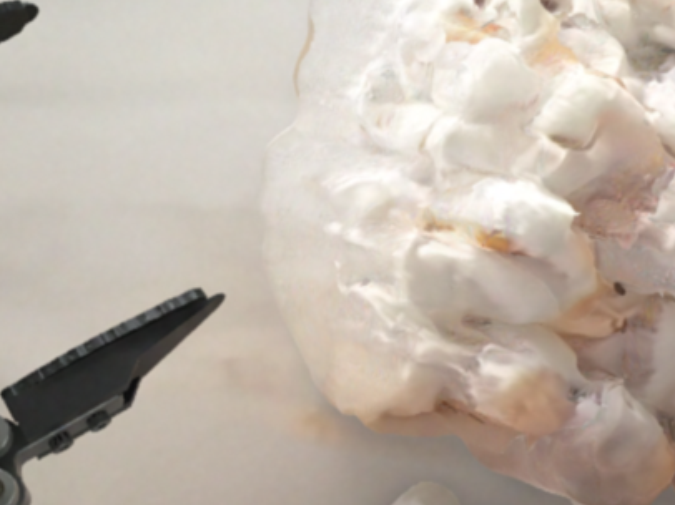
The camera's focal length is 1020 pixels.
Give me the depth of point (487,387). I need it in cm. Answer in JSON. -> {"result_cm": 42.7}
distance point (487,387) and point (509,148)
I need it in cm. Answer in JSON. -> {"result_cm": 10.2}
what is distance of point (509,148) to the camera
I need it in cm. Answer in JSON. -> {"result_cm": 43.8}
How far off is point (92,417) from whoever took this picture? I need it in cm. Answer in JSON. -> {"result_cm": 25.2}
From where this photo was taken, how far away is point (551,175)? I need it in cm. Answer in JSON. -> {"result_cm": 42.6}
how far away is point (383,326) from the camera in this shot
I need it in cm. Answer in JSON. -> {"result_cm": 44.4}
